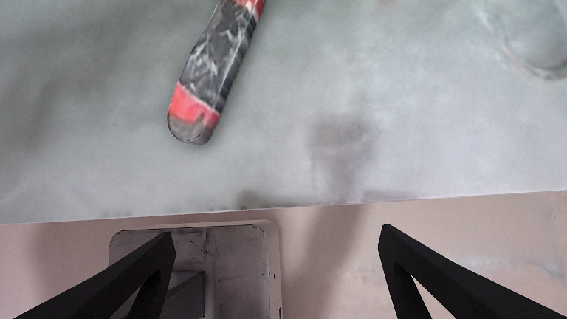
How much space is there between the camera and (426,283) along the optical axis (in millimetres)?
79

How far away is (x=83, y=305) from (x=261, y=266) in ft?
2.350

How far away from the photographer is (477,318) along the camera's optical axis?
61 millimetres

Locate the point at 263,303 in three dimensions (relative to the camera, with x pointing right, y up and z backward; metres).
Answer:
(-0.053, -0.392, -0.715)

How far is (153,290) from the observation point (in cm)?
9.7

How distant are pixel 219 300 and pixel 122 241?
351 millimetres

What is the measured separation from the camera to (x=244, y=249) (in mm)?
743

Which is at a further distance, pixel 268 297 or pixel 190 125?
pixel 268 297

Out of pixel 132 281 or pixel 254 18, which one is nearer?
pixel 132 281

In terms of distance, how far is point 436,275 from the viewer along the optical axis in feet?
0.244

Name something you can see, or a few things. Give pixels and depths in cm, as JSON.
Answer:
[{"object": "knife", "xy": [200, 109], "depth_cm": 20.8}]

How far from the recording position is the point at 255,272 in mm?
729

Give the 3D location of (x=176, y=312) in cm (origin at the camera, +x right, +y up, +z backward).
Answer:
(-24.6, -35.3, -60.3)

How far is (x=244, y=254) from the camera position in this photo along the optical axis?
74.1 cm

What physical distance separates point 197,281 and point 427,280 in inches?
29.46

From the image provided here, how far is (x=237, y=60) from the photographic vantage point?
220 millimetres

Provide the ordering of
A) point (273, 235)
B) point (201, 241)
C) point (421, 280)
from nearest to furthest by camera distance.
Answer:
point (421, 280) < point (201, 241) < point (273, 235)

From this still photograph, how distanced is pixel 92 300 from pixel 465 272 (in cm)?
9.7
